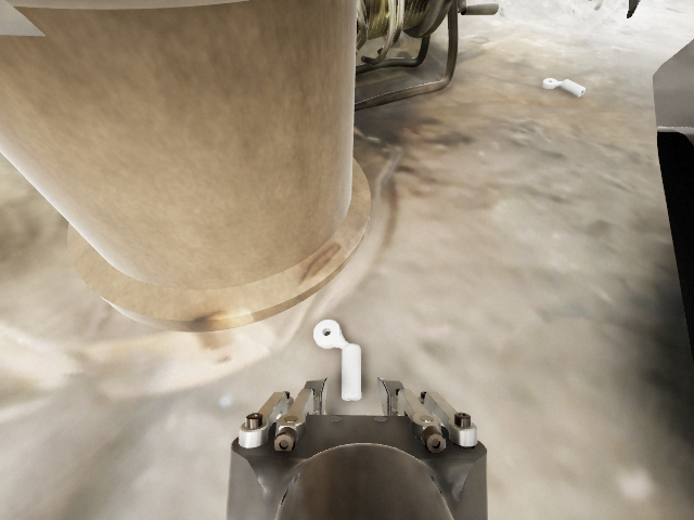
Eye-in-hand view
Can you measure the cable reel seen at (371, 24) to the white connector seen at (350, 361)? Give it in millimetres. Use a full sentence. The vector from the cable reel seen at (371, 24) to the white connector seen at (350, 361) has a length of 468 mm.
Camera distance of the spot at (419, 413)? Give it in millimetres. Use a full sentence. Along the camera's viewing axis, the spot at (419, 413) is 118 mm out.
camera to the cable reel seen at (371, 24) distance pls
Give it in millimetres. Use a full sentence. The picture puts the cable reel seen at (371, 24) at a depth of 427 mm.
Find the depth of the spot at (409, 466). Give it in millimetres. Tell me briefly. The spot at (409, 466) is at a depth of 77 mm.
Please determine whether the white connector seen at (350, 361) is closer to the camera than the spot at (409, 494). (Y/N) N
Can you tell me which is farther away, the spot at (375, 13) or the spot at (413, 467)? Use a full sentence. Out of the spot at (375, 13) and the spot at (413, 467), the one further from the camera is the spot at (375, 13).
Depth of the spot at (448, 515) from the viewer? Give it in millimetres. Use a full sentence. From the viewpoint of this photo, the spot at (448, 515) is 68 mm away.
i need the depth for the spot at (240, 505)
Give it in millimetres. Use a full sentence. The distance from the camera to the spot at (240, 505) is 97 mm.
